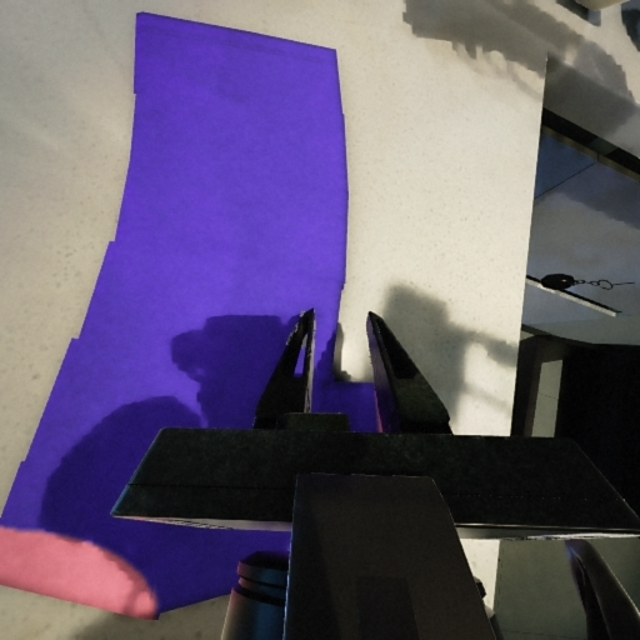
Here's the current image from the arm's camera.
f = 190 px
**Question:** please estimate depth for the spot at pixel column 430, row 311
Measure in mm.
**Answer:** It's 172 mm away.

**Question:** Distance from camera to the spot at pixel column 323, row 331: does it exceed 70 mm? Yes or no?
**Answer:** Yes.

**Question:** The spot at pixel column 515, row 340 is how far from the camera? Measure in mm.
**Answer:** The camera is 183 mm from the spot at pixel column 515, row 340.

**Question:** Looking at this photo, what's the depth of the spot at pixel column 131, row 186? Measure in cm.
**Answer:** About 13.4 cm.

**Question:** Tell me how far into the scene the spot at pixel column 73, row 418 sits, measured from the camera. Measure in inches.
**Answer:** I'd estimate 4.4 in.

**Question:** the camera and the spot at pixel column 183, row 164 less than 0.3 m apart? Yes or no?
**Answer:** Yes.

